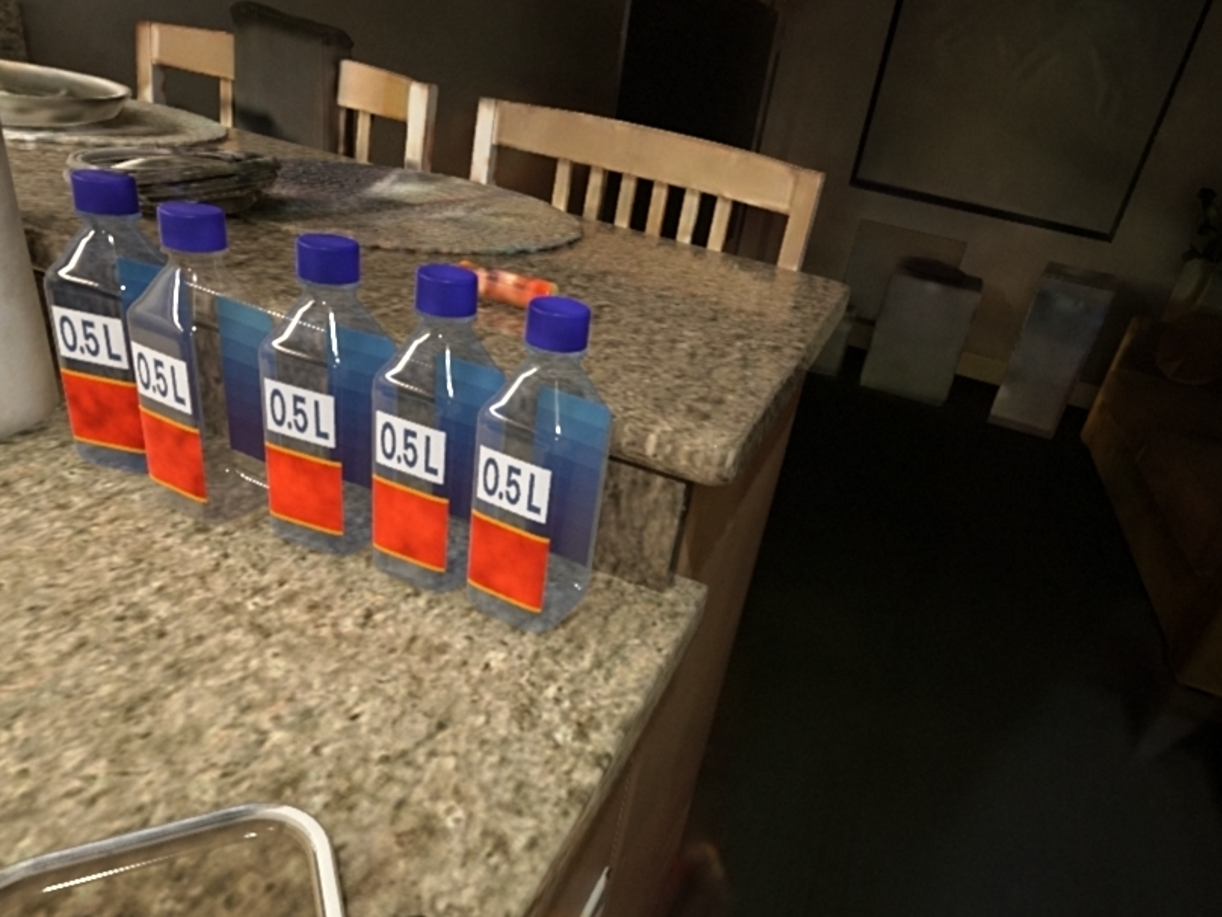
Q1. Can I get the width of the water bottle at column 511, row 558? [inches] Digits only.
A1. 2.8

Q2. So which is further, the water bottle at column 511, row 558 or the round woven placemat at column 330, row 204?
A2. round woven placemat

